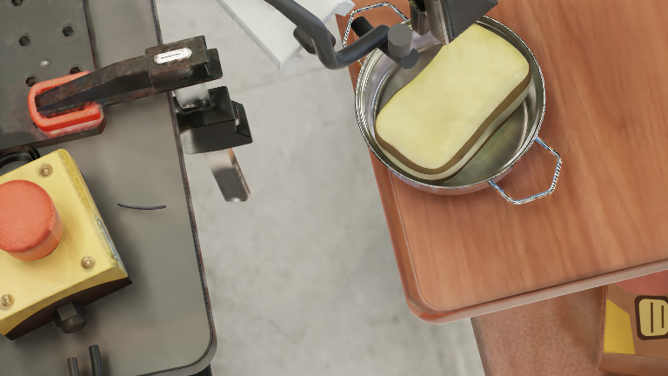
I'm wondering how far the spot at <49, 269> is from the yellow block located at <437, 117>. Measure in millimeters.
~221 mm.
Can you tell how far the spot at <22, 347> is from the camera? Measure in millimeters.
~1156 mm.
From the camera, how far is the spot at <508, 96>? Measure in millimeters.
~1085 mm.
Is the spot at <541, 320> or is the spot at <624, 251> the farther one from the camera?
The spot at <541, 320>.
is the spot at <597, 310> more distant from the lens than the spot at <564, 38>
Write 1 for yes and 0 for no.
1
